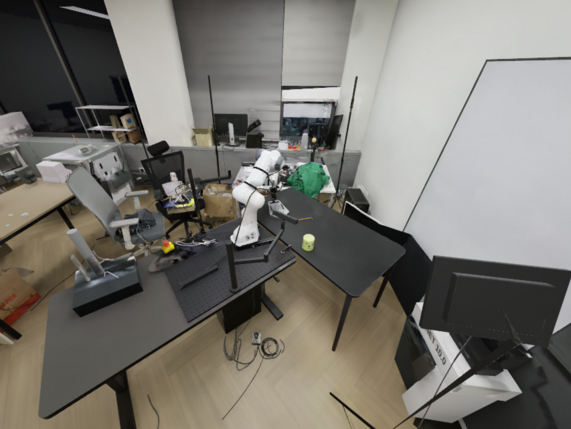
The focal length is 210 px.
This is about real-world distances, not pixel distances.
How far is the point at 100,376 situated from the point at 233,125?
3.327 m

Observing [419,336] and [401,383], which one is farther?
[401,383]

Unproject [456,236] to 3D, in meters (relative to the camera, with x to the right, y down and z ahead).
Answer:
(1.169, 0.150, 1.614)

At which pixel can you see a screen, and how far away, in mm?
[231,123], 3355 mm

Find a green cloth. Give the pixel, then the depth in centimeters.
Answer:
(305, 173), 243.7 centimeters

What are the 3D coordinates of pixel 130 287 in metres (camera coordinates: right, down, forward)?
(-0.923, 0.428, 1.162)

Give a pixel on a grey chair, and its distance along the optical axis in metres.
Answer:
[106, 212], 2.001 metres

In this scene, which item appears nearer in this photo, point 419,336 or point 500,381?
point 500,381

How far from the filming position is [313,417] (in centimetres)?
144.0

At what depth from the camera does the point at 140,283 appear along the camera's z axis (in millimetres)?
1227

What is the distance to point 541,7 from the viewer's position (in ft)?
3.921

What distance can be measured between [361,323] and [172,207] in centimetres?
230.5

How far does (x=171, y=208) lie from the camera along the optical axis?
2346 mm

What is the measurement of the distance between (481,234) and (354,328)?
1191 mm

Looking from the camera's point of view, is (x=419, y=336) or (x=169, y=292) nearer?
(x=169, y=292)

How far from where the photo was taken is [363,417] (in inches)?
58.08

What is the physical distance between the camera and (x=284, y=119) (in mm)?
3477

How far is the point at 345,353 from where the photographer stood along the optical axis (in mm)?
1784

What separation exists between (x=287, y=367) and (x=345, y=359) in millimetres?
465

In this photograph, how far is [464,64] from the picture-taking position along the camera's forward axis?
1637mm
